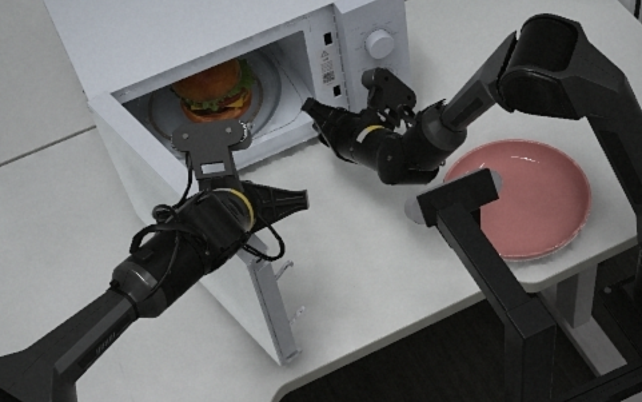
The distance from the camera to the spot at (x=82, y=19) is 1.43 m.
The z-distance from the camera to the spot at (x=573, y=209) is 1.42 m.
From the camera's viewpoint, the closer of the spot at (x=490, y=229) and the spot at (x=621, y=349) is the spot at (x=490, y=229).
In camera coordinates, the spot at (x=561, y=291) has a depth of 2.09 m.
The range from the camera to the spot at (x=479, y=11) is 1.71 m.
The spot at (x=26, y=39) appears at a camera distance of 1.82 m.
